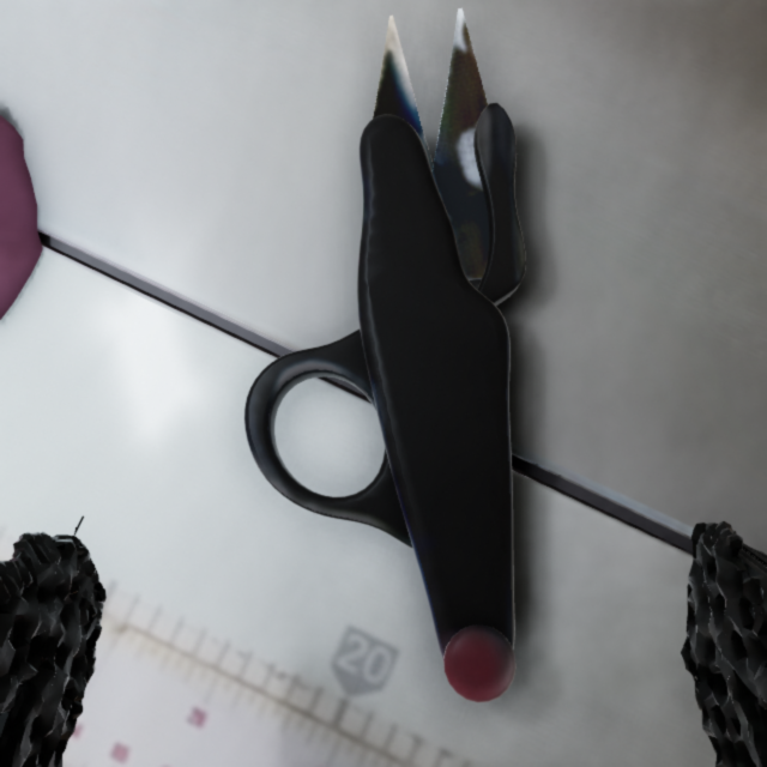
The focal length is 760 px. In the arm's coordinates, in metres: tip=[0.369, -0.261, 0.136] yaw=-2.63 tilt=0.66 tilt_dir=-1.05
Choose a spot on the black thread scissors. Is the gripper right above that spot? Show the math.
Black thread scissors: at (450, 361)
Where the gripper would land: (392, 542)
Offset right in the image ≈ 0.011 m
Offset up in the image ≈ 0.033 m
Image right, in the arm's axes = (cos(yaw), sin(yaw)) = (cos(-2.63), sin(-2.63)) = (-0.872, -0.490)
Image up, in the arm's axes = (-sin(yaw), cos(yaw)) = (0.490, -0.872)
Move = offset right * image right + offset up * image up = 0.011 * (-0.872, -0.490) + 0.033 * (0.490, -0.872) = (0.007, -0.034) m
New position = tip + move = (0.369, -0.261) + (0.007, -0.034) = (0.376, -0.295) m
Distance to move = sqrt(0.007^2 + (-0.034)^2) = 0.035 m
Lined up (within 0.02 m)? 0.035 >= 0.02, so no
